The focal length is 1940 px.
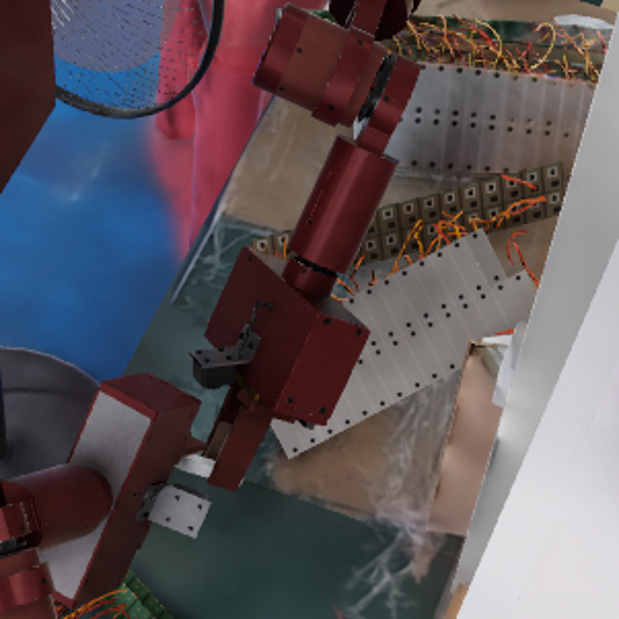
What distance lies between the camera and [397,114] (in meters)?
1.299

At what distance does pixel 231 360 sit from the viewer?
133.5 centimetres

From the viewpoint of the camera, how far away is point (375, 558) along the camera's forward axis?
4.868 ft

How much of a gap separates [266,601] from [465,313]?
0.276 m

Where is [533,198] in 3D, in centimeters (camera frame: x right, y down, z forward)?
(18.8, -9.3, 164.8)

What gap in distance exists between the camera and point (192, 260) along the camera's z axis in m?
1.647

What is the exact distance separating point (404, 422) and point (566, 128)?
12.72 inches

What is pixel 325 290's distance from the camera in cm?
133.8

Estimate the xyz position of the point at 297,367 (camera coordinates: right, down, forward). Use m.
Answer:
(-0.008, 0.038, 1.287)

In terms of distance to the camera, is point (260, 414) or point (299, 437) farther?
point (299, 437)

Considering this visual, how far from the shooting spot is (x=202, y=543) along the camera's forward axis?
1.482 m

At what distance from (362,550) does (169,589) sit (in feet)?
0.499

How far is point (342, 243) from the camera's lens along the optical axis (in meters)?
1.323

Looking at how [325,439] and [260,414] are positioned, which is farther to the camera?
[325,439]

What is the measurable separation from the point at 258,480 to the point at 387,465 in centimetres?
10.4

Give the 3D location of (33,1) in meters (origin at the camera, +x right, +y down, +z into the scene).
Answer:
(-0.171, -0.191, 1.208)

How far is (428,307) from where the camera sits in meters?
1.527

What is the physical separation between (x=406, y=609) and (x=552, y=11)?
656 millimetres

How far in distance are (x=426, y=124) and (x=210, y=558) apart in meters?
0.456

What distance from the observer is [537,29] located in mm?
1758
